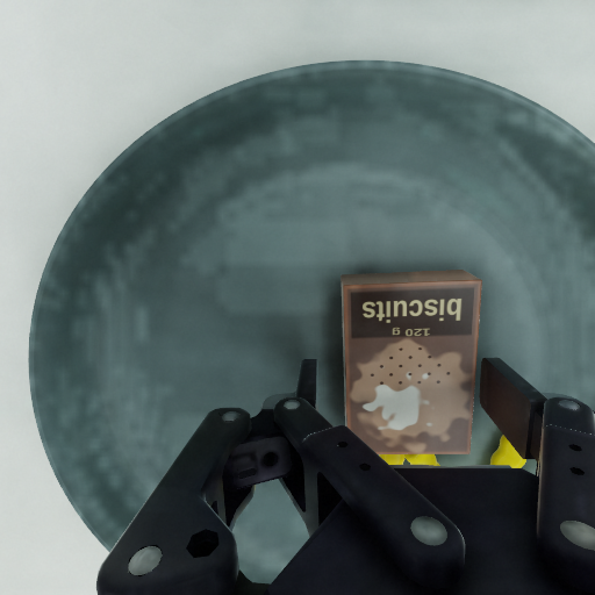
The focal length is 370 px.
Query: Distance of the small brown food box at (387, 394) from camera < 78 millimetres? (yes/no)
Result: No
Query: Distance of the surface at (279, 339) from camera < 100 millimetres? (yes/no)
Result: No
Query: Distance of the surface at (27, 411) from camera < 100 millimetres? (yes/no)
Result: No
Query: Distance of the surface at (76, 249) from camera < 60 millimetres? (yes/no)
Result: No
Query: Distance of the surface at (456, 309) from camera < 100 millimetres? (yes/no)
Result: No
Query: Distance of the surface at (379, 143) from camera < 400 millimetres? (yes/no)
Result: Yes
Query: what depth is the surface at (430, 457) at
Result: Approximately 168 millimetres
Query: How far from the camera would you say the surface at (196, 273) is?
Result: Approximately 166 millimetres
